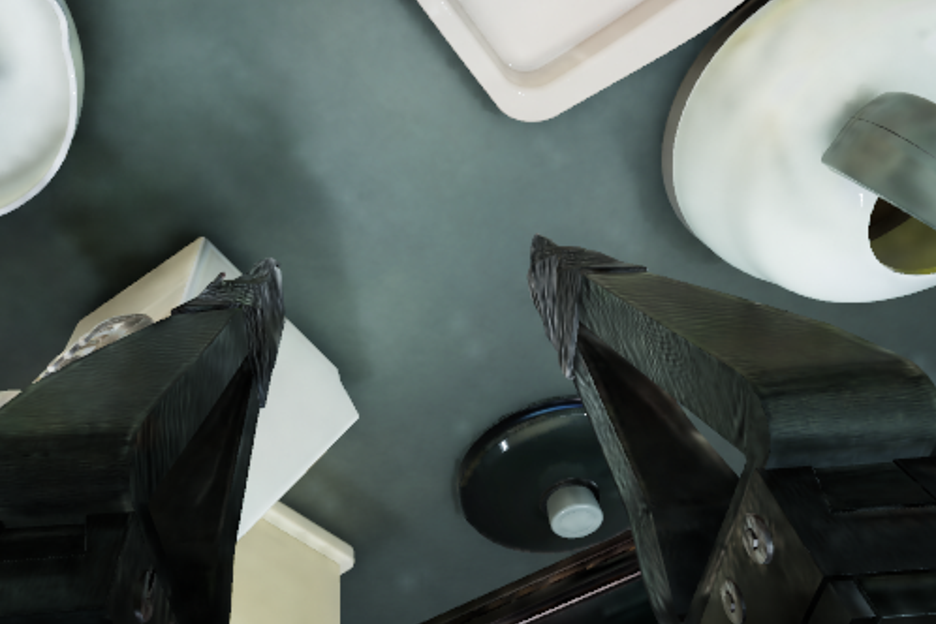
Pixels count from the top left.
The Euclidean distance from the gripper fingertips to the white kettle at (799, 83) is 5.9 inches.
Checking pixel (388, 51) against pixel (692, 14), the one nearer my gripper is pixel (388, 51).
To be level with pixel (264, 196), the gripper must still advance 4.6 inches.
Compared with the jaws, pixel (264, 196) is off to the left.
